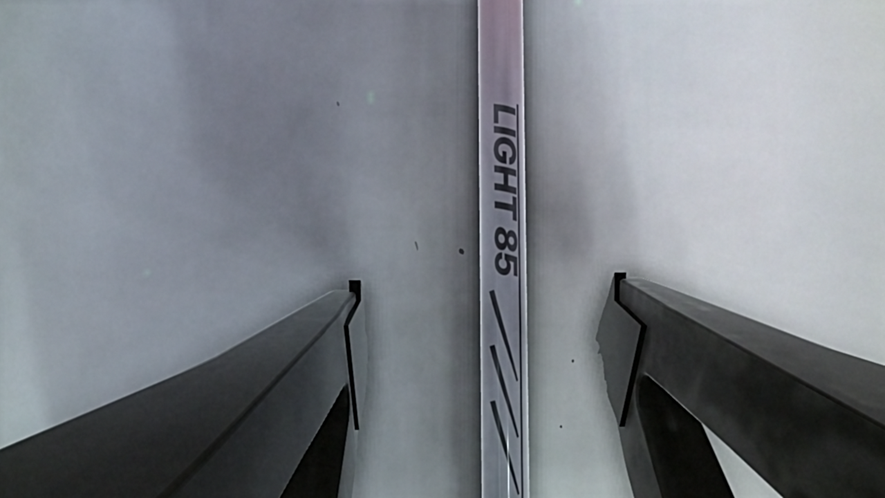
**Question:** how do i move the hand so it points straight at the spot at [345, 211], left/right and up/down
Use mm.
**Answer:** 23 mm to the left and 9 mm up

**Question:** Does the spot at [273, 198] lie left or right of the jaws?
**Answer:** Left

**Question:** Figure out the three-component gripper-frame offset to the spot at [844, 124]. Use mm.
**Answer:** 65 mm to the right, 23 mm up and 28 mm forward

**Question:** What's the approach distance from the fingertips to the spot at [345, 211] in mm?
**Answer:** 20 mm

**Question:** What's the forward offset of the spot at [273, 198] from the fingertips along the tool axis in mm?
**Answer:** 21 mm

